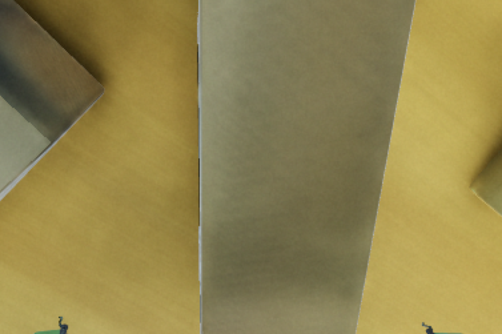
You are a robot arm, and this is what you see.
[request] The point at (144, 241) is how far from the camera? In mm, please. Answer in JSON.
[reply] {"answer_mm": 231}
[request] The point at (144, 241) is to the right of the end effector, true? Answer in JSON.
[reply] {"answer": false}
